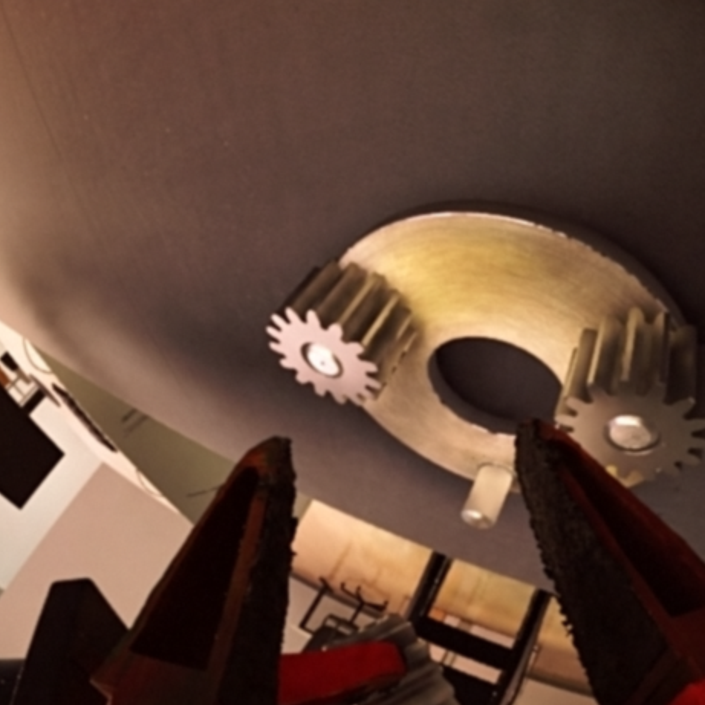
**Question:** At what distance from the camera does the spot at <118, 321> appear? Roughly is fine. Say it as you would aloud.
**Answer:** Thirty-two centimetres.

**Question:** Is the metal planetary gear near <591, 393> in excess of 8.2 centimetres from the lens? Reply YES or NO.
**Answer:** YES.

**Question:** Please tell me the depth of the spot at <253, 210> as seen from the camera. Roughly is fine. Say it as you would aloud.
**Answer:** Seventeen centimetres.

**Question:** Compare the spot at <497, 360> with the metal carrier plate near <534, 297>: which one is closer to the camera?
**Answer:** The metal carrier plate near <534, 297>.

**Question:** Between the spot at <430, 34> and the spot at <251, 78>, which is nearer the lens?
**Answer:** The spot at <430, 34>.

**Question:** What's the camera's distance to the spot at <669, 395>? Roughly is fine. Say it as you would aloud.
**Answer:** Ten centimetres.

